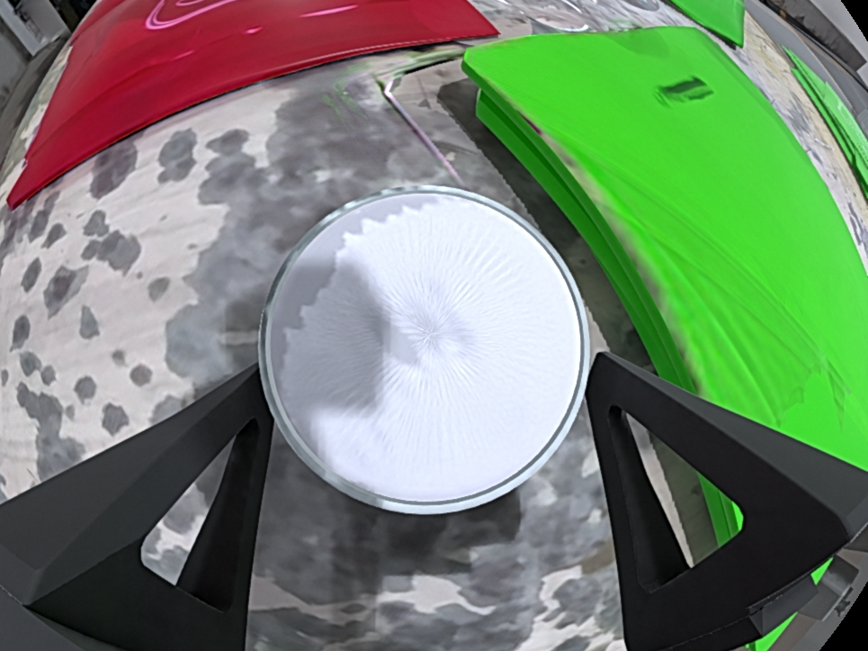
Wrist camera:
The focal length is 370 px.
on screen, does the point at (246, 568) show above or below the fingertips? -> below
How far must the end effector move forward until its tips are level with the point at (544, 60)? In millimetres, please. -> 135
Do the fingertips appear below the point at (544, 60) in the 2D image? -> yes
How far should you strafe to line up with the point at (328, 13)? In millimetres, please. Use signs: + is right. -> -62
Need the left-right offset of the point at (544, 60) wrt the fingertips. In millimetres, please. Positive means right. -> +67
